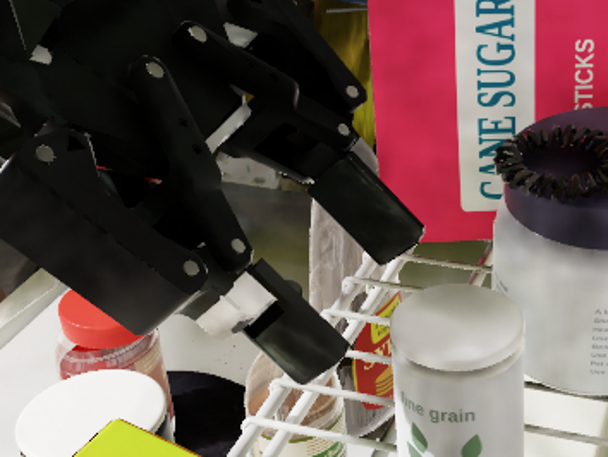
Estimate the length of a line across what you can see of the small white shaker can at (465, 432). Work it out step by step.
Physical size ≈ 4.0 cm
Edge pixels: (397, 432), (523, 432)
Apparent size = 523 - 397 = 126 px
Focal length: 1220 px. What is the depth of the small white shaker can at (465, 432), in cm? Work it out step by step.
Distance = focal length × physical size / apparent size = 1220 × 4.0 / 126 = 38.7 cm
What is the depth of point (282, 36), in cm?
41.2
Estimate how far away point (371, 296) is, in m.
0.58
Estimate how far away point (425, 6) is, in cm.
52.2
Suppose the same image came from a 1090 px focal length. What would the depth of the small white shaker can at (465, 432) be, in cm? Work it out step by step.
Distance = focal length × physical size / apparent size = 1090 × 4.0 / 126 = 34.6 cm
